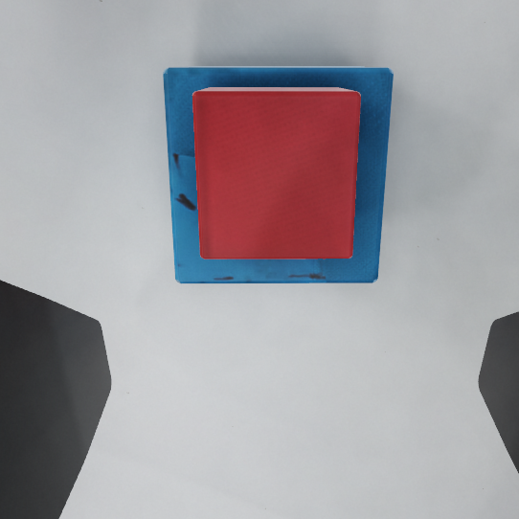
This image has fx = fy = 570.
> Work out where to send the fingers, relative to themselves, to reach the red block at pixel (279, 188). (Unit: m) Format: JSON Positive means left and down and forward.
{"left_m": 0.00, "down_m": -0.01, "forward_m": 0.03}
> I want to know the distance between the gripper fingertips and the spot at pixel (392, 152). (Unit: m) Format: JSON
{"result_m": 0.11}
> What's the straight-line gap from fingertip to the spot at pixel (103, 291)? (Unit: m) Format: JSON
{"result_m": 0.13}
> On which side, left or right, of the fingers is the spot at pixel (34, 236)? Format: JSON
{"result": "left"}
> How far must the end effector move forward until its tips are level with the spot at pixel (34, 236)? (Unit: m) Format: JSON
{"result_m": 0.10}
